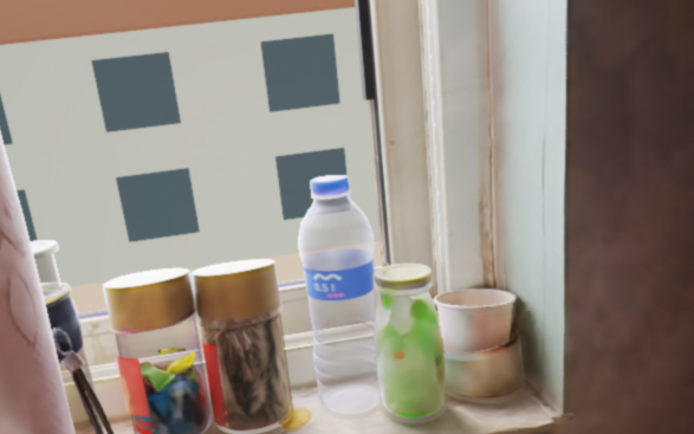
1. I'd like the distance from the camera to the small jar located at column 409, row 356. In cm, please. Round it.
50 cm
2. How far does the water bottle located at column 341, row 287 lie from the point of view of this shot, in cm? Round it.
50 cm
3. Give me the depth of the point at column 378, row 360. In cm, please. Round it.
52 cm
4. What depth would a depth sensor at the camera report for the point at column 8, row 306, in cm? Round it.
31 cm
5. What depth does the camera see the point at column 472, row 313 at, in cm? Round it.
54 cm
6. Is the point at column 60, row 418 at a shallower depth than the point at column 426, row 324?
yes
